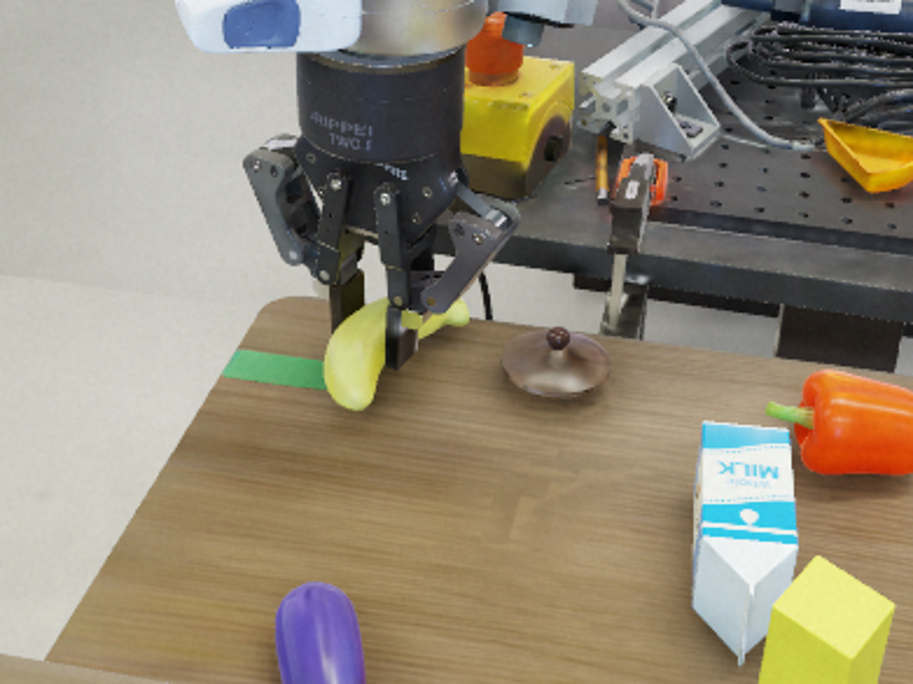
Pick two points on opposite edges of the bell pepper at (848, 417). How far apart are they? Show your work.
Physical span ≈ 4.6 cm
Endpoints: (848, 374), (848, 473)
Apparent span = 473 - 374 = 99 px
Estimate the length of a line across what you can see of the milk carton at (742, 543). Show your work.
Physical span ≈ 4.2 cm
Endpoints: (694, 543), (797, 543)
Apparent span = 797 - 694 = 103 px
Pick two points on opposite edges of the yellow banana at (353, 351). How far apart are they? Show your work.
Physical span ≈ 2.8 cm
Endpoints: (327, 350), (384, 354)
Apparent span = √((384 - 327)² + (354 - 350)²) = 57 px
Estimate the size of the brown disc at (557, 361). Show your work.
Physical span ≈ 5.6 cm
Endpoints: (499, 361), (611, 361)
Apparent span = 611 - 499 = 112 px
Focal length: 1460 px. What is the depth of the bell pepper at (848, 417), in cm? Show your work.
Distance from the camera = focal length · physical span / apparent span = 1460 · 4.6 / 99 = 67.8 cm
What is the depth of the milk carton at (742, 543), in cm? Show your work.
Distance from the camera = focal length · physical span / apparent span = 1460 · 4.2 / 103 = 59.5 cm
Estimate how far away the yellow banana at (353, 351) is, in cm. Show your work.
Distance from the camera = focal length · physical span / apparent span = 1460 · 2.8 / 57 = 71.7 cm
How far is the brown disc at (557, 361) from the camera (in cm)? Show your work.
Distance from the camera = focal length · physical span / apparent span = 1460 · 5.6 / 112 = 73.0 cm
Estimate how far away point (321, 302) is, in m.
0.79
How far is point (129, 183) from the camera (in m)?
2.29
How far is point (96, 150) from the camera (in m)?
2.38
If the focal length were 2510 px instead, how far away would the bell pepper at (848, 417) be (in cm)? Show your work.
Distance from the camera = focal length · physical span / apparent span = 2510 · 4.6 / 99 = 116.6 cm
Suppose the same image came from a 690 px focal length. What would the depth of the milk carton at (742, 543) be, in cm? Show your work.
Distance from the camera = focal length · physical span / apparent span = 690 · 4.2 / 103 = 28.1 cm
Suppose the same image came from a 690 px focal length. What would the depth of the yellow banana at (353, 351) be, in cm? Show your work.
Distance from the camera = focal length · physical span / apparent span = 690 · 2.8 / 57 = 33.9 cm
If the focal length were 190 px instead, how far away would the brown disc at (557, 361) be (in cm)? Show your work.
Distance from the camera = focal length · physical span / apparent span = 190 · 5.6 / 112 = 9.5 cm
